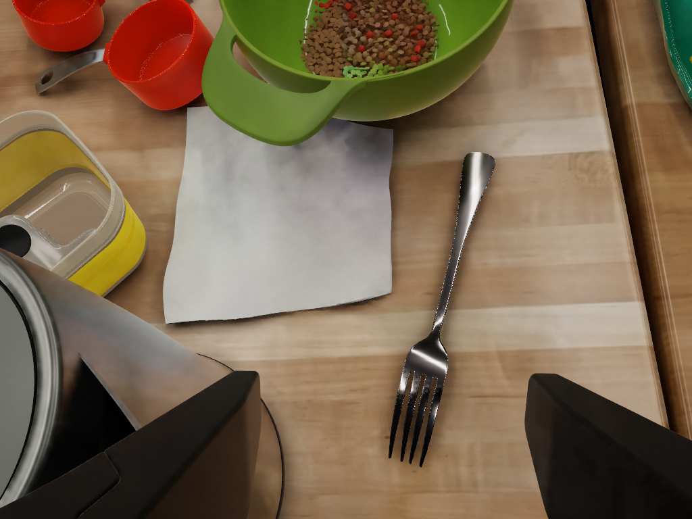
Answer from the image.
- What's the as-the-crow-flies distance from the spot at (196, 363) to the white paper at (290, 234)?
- 147 mm.
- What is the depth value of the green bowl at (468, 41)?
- 372 mm.
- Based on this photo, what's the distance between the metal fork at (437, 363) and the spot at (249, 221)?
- 158 mm.
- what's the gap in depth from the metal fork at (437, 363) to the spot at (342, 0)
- 117 mm.
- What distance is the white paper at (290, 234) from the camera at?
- 436 mm.
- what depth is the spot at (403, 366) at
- 377 mm.
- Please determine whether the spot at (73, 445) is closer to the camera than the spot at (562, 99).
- Yes.
